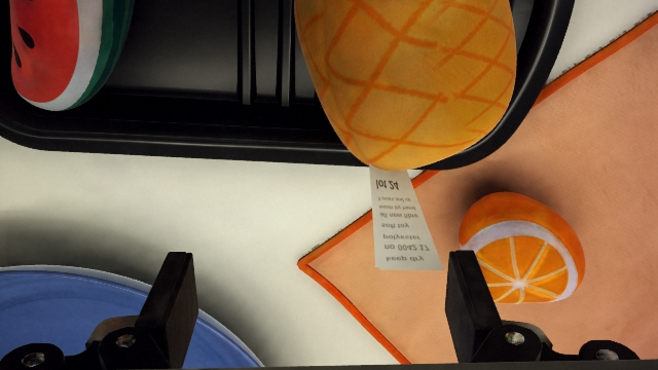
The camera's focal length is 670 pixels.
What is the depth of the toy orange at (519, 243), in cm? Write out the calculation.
Actual size ~ 5.6 cm
Endpoints: (488, 195), (556, 300)
Size in the image = sqrt((556 - 488)**2 + (300 - 195)**2) = 125 px
Distance = focal length * actual size / size in the image = 670 * 5.6 / 125 = 30.0 cm
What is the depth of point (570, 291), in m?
0.299
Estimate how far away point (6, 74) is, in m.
0.290
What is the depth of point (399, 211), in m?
0.244
